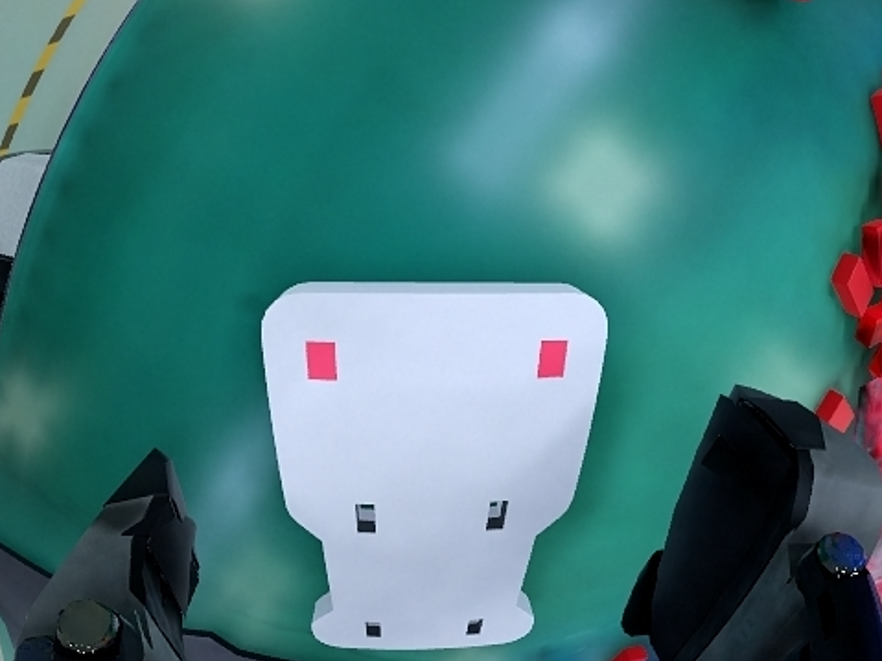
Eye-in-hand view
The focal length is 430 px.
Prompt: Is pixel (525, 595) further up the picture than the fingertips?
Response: No.

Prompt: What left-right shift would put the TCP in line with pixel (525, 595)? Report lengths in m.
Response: 0.033m right.

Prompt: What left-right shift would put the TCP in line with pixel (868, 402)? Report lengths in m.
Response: 0.178m right.

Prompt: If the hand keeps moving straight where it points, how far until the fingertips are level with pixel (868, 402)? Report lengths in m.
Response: 0.006m.

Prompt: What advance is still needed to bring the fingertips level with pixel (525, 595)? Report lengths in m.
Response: 0.012m.

